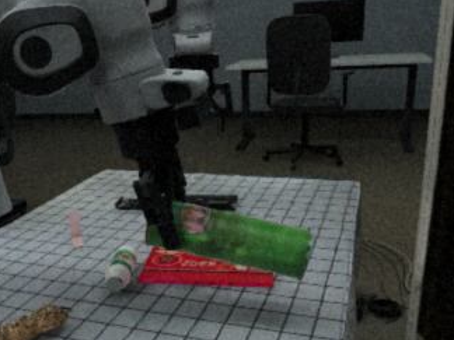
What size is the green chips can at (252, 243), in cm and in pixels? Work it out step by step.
Actual size ≈ 16.1 cm
Endpoints: (178, 228), (309, 255)
Size in the image = √((309 − 178)² + (255 − 228)²) = 134 px
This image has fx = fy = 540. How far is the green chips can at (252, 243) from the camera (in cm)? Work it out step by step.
Depth = focal length × actual size ÷ size in the image = 540 × 16.1 ÷ 134 = 64.9 cm
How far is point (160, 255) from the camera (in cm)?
90.9
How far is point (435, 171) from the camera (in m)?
1.579
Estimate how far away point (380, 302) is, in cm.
212.5
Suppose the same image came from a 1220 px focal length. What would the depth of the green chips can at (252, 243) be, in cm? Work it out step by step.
Depth = focal length × actual size ÷ size in the image = 1220 × 16.1 ÷ 134 = 146.6 cm
